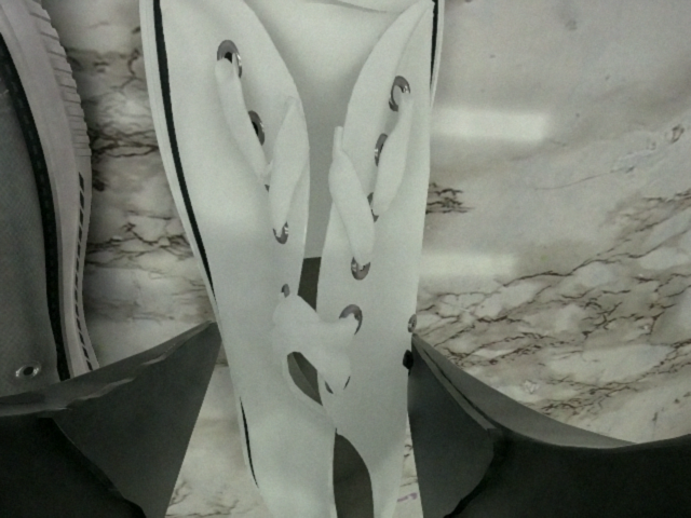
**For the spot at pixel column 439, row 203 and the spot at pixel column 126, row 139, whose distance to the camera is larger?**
the spot at pixel column 439, row 203

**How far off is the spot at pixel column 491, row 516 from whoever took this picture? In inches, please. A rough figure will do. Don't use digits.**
three inches

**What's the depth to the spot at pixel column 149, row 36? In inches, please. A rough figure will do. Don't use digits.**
four inches

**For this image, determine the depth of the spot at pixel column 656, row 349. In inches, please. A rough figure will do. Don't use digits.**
eight inches

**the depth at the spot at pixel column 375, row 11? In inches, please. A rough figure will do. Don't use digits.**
four inches

